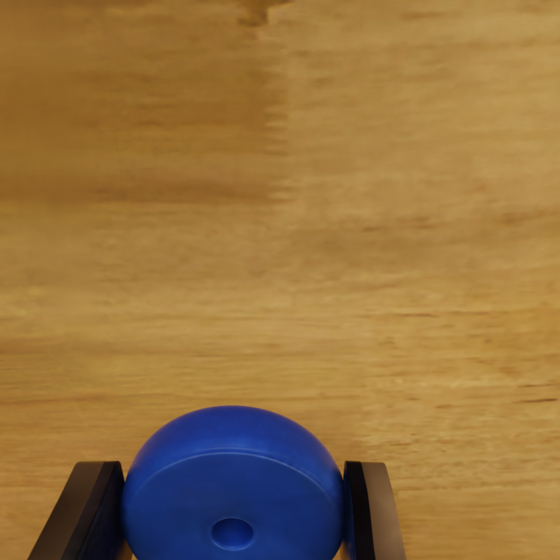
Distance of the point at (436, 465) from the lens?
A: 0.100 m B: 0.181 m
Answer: B
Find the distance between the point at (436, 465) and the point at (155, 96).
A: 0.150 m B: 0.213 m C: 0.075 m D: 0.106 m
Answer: A
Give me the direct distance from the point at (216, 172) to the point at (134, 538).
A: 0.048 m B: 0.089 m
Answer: B
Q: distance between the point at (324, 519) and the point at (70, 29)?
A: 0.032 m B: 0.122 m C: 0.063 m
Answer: B
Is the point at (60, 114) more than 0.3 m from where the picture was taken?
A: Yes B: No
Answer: B
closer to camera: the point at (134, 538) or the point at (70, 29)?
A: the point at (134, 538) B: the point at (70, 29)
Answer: A
